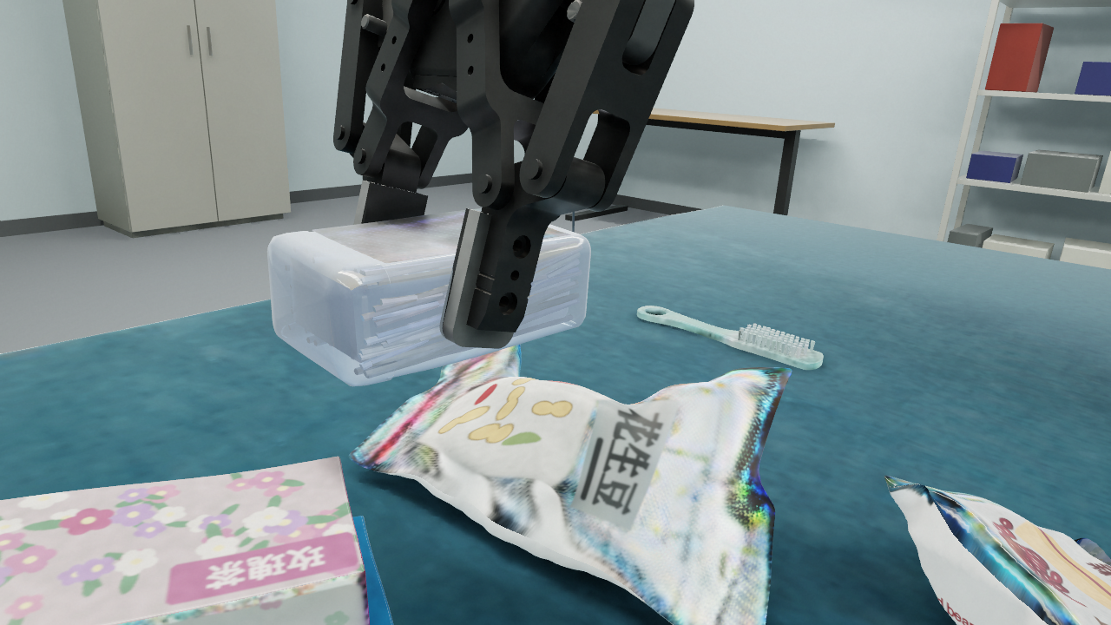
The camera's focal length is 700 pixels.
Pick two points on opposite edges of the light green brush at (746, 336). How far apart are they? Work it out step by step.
True size ≈ 15.8 cm
Edges: (645, 306), (822, 359)
Size in the image = √((822 − 645)² + (359 − 306)²) = 185 px
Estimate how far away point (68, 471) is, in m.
0.350
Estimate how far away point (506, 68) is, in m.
0.190
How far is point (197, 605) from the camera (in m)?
0.151
